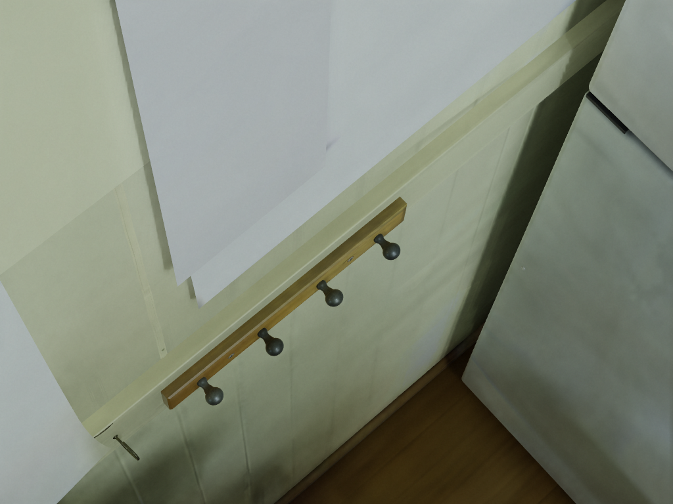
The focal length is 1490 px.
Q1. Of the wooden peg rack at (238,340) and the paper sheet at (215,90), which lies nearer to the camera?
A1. paper sheet

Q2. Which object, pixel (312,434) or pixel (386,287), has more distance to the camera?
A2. pixel (312,434)

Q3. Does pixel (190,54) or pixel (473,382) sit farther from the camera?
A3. pixel (473,382)

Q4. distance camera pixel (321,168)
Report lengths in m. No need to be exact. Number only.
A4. 1.3

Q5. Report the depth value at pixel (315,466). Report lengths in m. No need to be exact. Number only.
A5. 2.6

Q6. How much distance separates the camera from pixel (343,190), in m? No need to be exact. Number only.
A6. 1.4

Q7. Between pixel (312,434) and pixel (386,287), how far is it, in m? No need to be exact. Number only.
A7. 0.5

